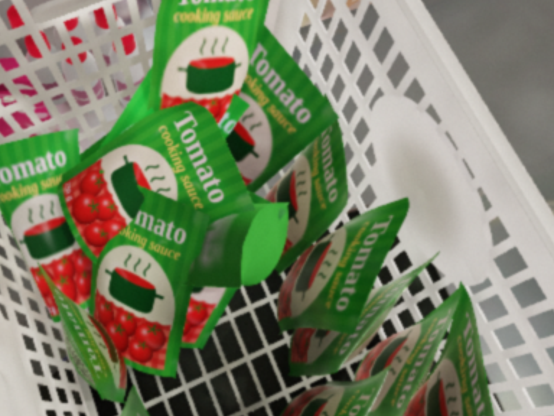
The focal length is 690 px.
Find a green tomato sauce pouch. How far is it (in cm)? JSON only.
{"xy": [91, 350], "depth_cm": 51.9}
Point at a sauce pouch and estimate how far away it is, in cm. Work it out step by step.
Pixel: (93, 201)
Edges: (62, 209), (230, 152)
Size in pixels = sqrt((230 - 62)^2 + (209 - 152)^2) = 177 px
Physical size ≈ 16.1 cm
Distance = focal length * physical size / size in pixels = 690 * 16.1 / 177 = 62.8 cm
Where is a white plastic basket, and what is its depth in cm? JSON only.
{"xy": [398, 133], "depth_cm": 49.7}
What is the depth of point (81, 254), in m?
0.647
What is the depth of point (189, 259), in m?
0.580
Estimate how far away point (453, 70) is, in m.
0.423
